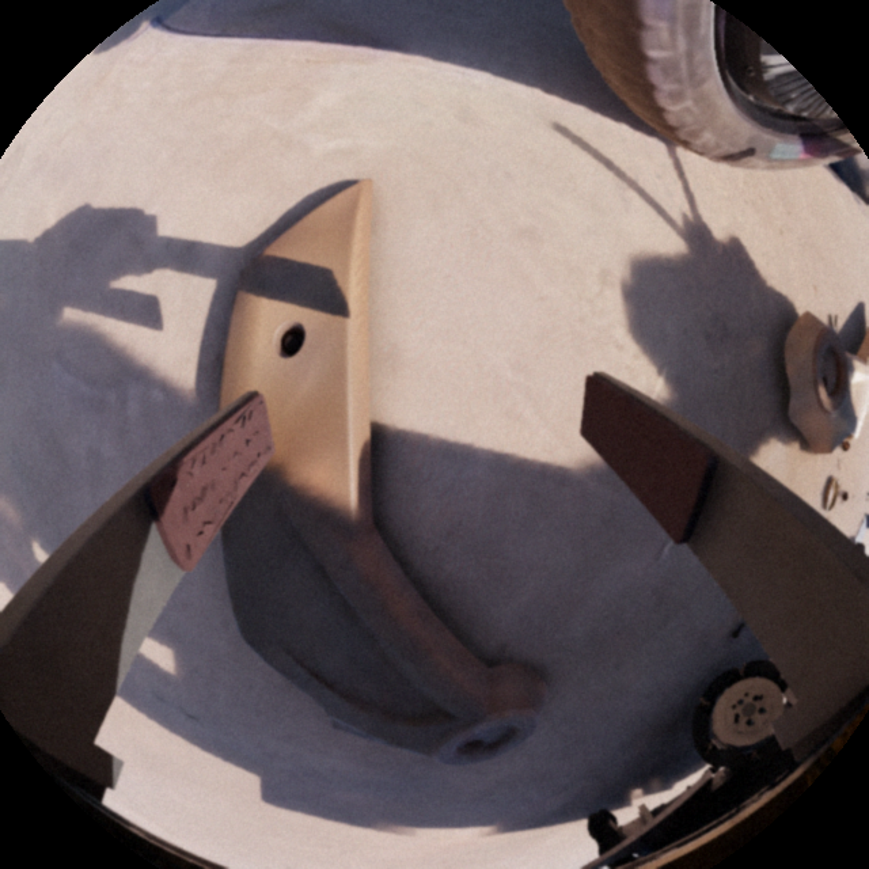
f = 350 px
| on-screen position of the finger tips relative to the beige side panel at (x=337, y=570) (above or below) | above |
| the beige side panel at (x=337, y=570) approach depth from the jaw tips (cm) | 2.7 |
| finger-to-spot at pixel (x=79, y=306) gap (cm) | 28.5 |
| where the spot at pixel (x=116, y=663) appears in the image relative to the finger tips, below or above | below |
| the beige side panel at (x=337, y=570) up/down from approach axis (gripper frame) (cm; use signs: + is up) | -9.1 |
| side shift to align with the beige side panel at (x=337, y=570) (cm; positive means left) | 4.4 |
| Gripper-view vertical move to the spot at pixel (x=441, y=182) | up |
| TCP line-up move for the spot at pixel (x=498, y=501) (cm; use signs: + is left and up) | -4.2, -8.2 |
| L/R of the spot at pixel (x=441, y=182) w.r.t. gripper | right |
